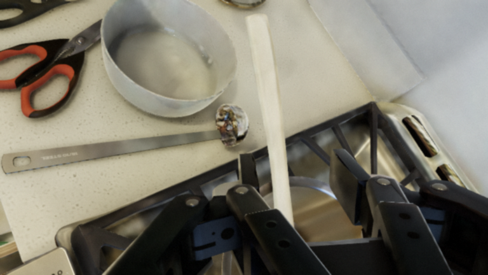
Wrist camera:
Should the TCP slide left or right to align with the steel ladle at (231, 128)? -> left
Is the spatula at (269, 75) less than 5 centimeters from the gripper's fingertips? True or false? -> false
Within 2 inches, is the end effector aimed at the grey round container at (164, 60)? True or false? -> false
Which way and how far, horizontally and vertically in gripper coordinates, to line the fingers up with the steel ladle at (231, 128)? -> left 2.6 centimeters, down 7.2 centimeters
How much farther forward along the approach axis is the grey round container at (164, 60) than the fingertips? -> ~34.1 centimeters
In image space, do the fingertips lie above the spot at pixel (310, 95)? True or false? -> false
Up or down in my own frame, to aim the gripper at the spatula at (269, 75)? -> up
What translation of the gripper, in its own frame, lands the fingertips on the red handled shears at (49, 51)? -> left 24.9 centimeters, up 3.9 centimeters, forward 27.0 centimeters
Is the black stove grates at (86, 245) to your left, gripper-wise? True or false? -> true
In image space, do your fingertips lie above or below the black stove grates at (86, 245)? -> above
